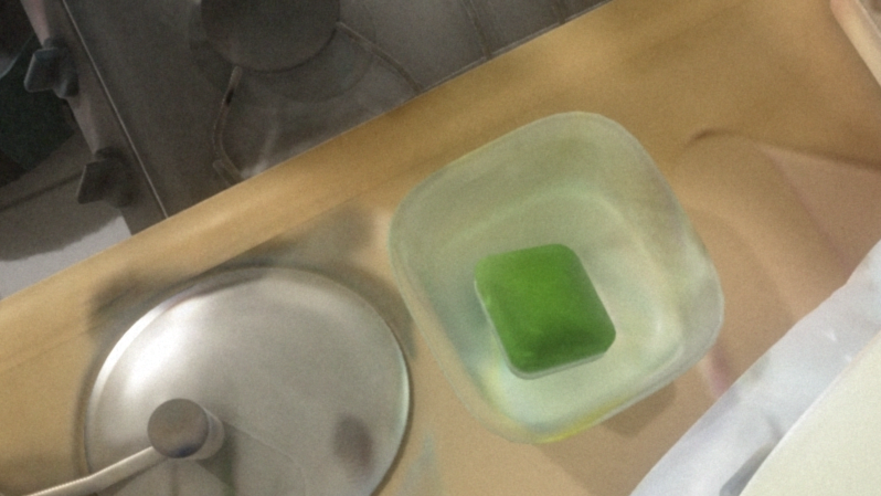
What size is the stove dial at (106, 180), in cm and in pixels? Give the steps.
True size ≈ 3.8 cm
Edges: (103, 201), (112, 146)
Size in the image = √((112 - 103)² + (201 - 146)²) = 56 px
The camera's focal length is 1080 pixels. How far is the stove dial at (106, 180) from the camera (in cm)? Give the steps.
Depth = focal length × true size / size in the image = 1080 × 3.8 / 56 = 73.3 cm
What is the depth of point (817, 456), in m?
0.263
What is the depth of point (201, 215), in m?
0.595
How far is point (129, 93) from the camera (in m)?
0.676
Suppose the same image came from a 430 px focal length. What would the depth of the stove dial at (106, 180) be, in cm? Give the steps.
Depth = focal length × true size / size in the image = 430 × 3.8 / 56 = 29.2 cm
